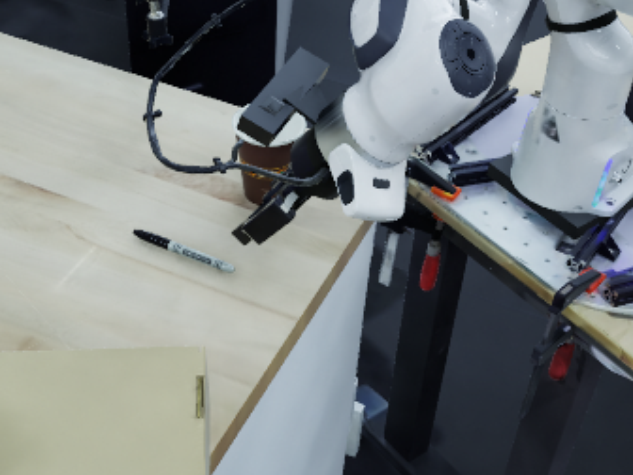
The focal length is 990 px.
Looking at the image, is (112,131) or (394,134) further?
(112,131)

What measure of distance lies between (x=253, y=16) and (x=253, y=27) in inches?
1.29

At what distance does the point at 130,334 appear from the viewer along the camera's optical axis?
3.519 feet

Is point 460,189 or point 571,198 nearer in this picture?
point 571,198

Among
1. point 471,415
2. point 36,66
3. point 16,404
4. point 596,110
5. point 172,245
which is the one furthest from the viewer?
point 471,415

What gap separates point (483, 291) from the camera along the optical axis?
7.917ft

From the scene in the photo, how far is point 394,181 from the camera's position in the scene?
0.97 metres

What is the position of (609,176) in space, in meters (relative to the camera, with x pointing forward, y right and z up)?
(1.343, 0.397, 0.083)

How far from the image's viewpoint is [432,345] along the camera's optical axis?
5.548 feet

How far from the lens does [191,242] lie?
1189mm

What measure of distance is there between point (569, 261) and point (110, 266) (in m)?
0.61

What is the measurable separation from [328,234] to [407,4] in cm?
37.1

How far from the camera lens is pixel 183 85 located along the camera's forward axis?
2718 millimetres

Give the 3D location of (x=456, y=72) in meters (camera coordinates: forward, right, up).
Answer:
(0.862, 0.122, 0.143)

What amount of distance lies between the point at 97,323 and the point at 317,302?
0.826ft

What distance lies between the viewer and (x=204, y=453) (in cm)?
85.9

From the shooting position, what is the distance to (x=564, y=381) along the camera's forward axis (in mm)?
1431
